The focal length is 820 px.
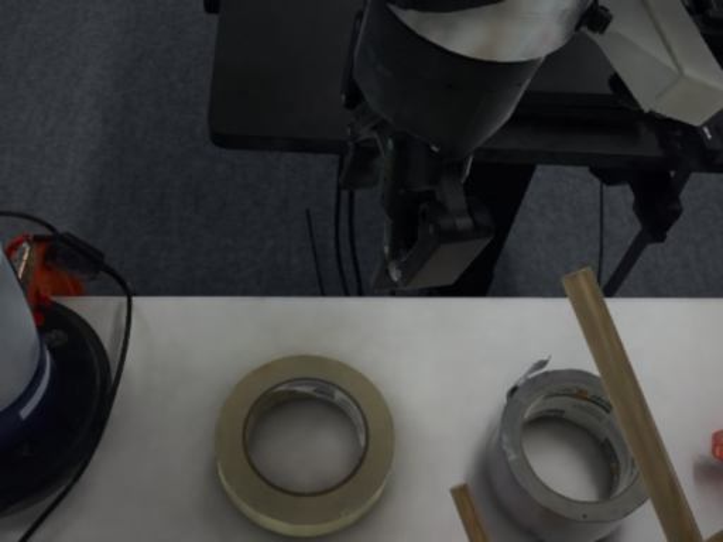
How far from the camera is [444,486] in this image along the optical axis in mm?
540

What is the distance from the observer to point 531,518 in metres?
0.51

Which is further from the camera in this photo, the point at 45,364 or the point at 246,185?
the point at 246,185

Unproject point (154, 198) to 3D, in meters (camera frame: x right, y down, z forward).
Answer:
(-0.397, -0.140, 1.565)

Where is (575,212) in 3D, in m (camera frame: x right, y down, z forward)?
(0.429, -0.117, 1.635)

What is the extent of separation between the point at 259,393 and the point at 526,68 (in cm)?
30.3

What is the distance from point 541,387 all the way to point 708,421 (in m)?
0.14

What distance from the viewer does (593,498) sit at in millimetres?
544

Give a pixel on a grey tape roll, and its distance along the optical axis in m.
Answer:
(575,518), 0.485 m

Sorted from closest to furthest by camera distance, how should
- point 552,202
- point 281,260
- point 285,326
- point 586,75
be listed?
point 285,326, point 586,75, point 281,260, point 552,202

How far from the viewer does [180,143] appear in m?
1.65

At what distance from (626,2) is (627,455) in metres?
0.32

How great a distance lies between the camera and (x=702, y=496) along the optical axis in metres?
0.55

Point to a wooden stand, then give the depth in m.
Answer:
(610,370), 0.221 m

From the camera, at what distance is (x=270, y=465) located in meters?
0.54

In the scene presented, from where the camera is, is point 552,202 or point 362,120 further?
point 552,202

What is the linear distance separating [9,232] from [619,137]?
1166 mm

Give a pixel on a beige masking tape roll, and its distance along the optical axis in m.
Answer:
(232, 467), 0.509 m

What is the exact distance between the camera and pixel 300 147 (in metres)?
0.70

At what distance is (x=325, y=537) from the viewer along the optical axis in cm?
51.5
